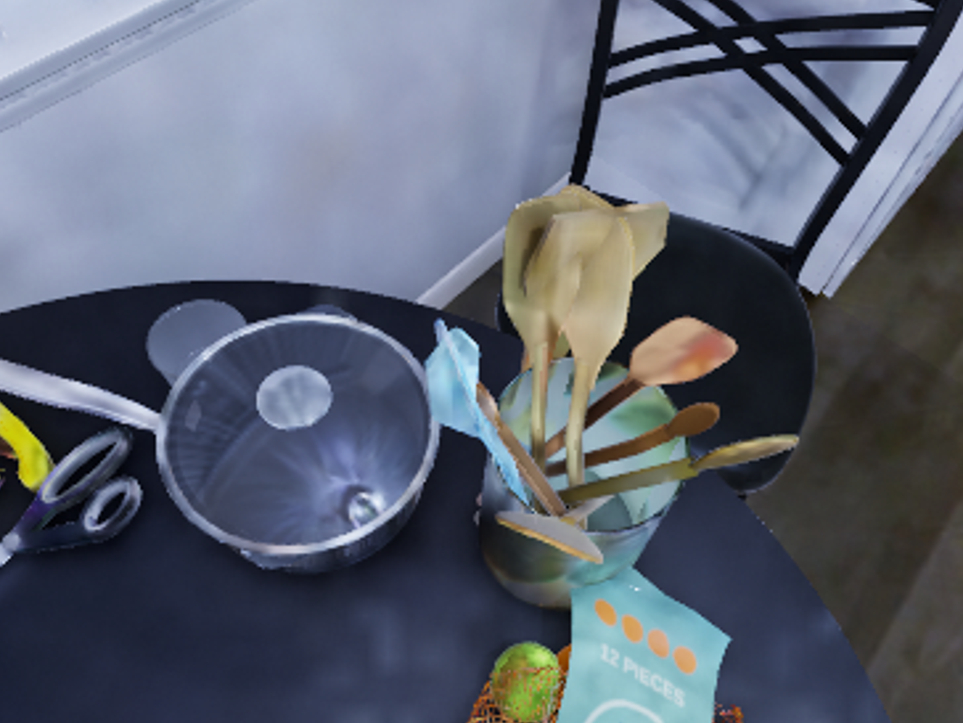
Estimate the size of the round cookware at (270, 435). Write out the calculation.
Actual span ≈ 20.0 cm
Edges: (156, 435), (438, 435)
Span in the image = 438 - 156 = 282 px
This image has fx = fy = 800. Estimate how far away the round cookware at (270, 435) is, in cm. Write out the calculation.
Depth = focal length * actual span / span in the image = 800 * 20.0 / 282 = 56.7 cm
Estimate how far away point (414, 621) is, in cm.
61.4
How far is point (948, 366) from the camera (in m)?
1.73
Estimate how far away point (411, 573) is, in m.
0.63
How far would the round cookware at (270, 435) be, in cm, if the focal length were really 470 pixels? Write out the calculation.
Depth = focal length * actual span / span in the image = 470 * 20.0 / 282 = 33.3 cm
